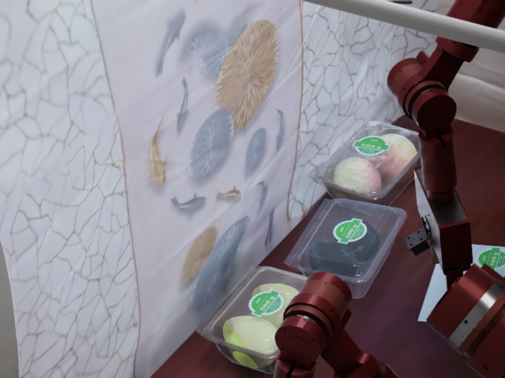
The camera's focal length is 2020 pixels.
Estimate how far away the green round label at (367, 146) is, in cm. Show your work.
True span ≈ 5.1 cm
Edges: (356, 150), (386, 140)
Span in pixels = √((386 - 356)² + (150 - 140)²) = 32 px
Distance = focal length · true span / span in pixels = 2020 · 5.1 / 32 = 321.9 cm
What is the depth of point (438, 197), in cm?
273.2
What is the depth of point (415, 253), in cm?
278.9
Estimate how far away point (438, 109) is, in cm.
265.5
